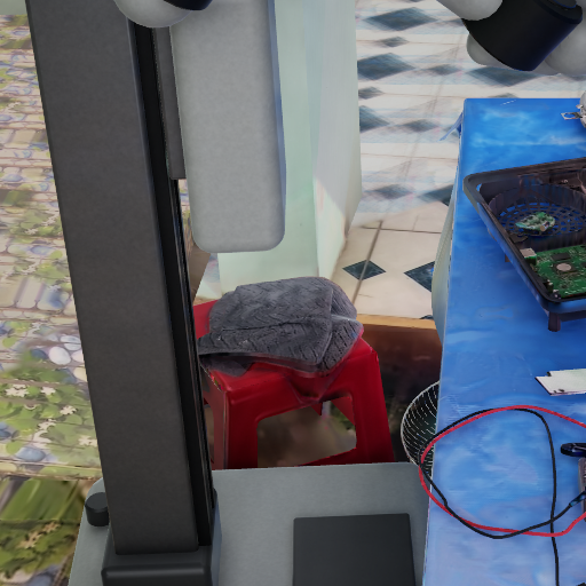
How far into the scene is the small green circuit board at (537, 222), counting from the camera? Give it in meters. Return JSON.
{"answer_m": 1.63}
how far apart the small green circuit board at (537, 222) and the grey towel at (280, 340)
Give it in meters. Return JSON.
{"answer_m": 0.54}
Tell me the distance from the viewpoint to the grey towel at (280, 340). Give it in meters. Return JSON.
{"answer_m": 2.07}
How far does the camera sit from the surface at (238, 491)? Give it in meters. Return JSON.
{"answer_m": 1.94}
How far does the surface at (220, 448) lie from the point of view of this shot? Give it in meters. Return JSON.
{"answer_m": 2.10}
